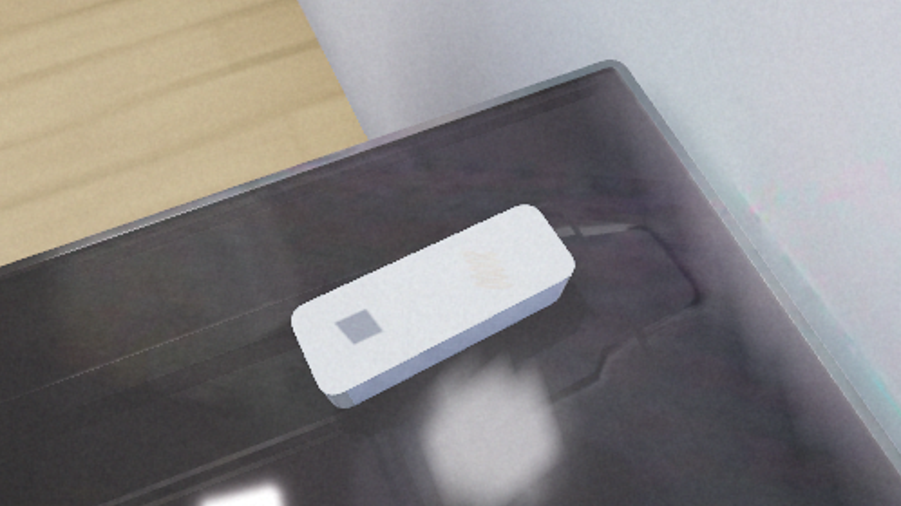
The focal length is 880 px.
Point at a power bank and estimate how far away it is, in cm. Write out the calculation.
Location: (402, 304)
Opposite edges: (309, 364), (558, 239)
Span in pixels = √((558 − 309)² + (364 − 239)²) = 279 px
Physical span ≈ 16.8 cm
Distance from the camera = focal length × physical span ÷ span in pixels = 880 × 16.8 ÷ 279 = 53.0 cm
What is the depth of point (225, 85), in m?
1.807
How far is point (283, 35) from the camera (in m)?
1.871
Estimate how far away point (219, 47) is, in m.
1.861
